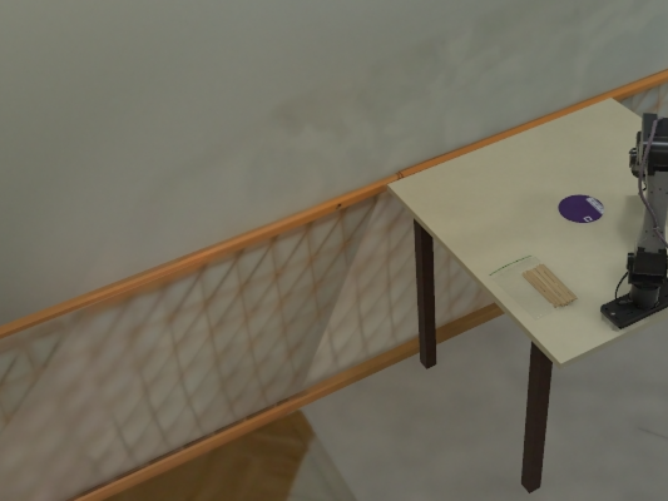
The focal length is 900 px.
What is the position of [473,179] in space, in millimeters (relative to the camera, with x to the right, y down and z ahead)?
(393, -200, 2544)

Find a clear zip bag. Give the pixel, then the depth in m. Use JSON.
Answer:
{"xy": [544, 287], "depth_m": 2.180}

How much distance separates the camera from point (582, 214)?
2.38 meters

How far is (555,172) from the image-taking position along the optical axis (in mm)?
2534

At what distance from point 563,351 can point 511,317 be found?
16.1 cm

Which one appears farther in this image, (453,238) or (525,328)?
(453,238)

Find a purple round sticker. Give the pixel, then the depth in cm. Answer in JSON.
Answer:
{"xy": [580, 206], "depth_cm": 240.9}

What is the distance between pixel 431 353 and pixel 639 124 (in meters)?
0.97

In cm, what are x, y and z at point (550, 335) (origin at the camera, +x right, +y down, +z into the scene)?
(50.0, 19.5, 207.7)

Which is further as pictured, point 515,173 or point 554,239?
point 515,173

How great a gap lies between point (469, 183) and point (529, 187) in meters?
0.17

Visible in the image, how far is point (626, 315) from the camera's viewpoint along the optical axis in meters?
2.07

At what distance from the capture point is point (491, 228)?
237.8 centimetres

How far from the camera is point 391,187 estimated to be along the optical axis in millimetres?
2553

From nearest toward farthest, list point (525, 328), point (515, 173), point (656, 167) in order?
1. point (656, 167)
2. point (525, 328)
3. point (515, 173)

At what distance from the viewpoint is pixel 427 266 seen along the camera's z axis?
270.4 centimetres

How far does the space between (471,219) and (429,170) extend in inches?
9.91

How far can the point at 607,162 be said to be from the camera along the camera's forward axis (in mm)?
2547

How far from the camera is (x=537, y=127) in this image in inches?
106.63
